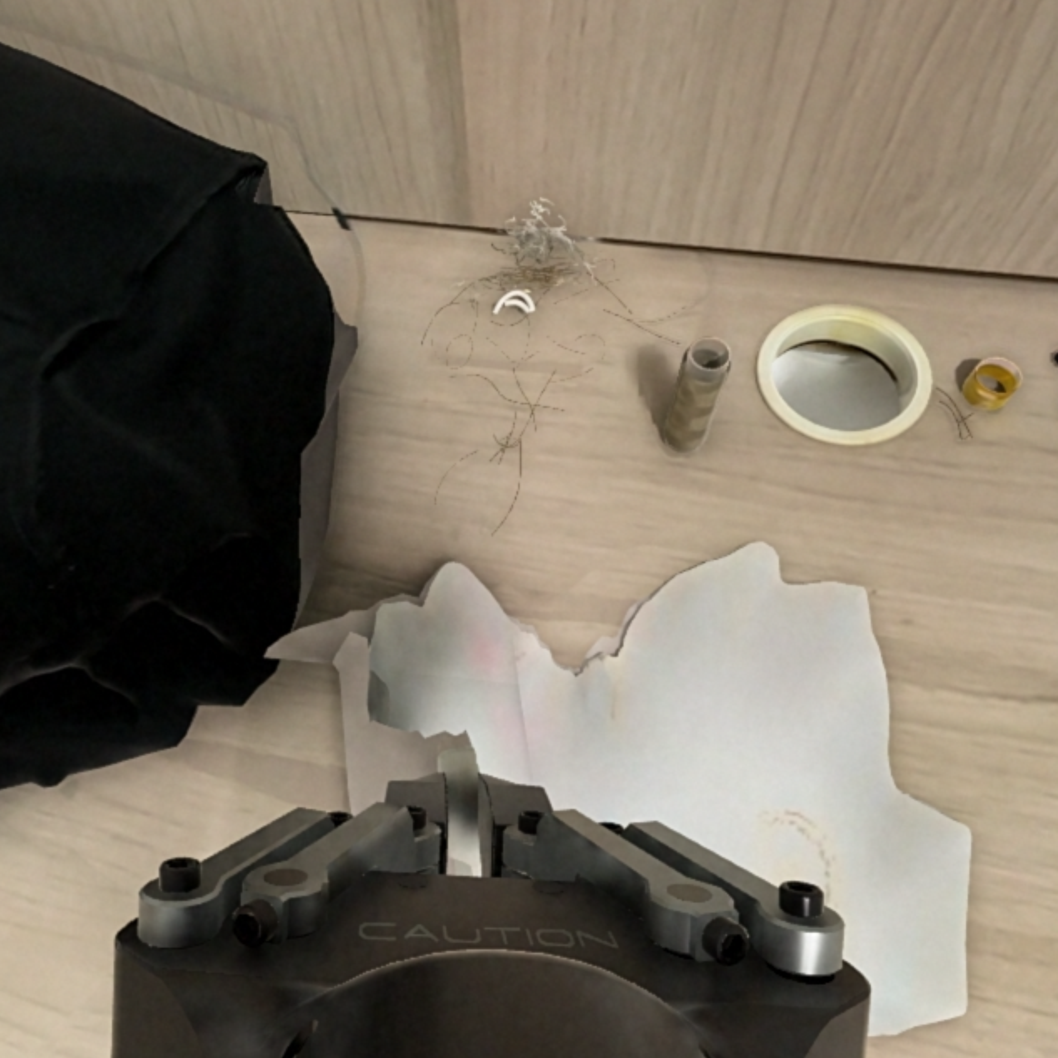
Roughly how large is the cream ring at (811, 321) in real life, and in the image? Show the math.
Physical size ≈ 7.3 cm
Edge pixels: (755, 375), (930, 375)
Size in the image = 930 - 755 = 175 px
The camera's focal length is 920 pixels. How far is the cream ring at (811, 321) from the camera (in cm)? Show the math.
Distance = focal length · physical size / size in the image = 920 · 7.3 / 175 = 38.4 cm
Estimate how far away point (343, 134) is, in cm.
42.0
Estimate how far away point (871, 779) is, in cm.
33.5
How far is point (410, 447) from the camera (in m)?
0.41
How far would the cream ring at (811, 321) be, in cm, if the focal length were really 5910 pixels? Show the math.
Distance = focal length · physical size / size in the image = 5910 · 7.3 / 175 = 246.5 cm
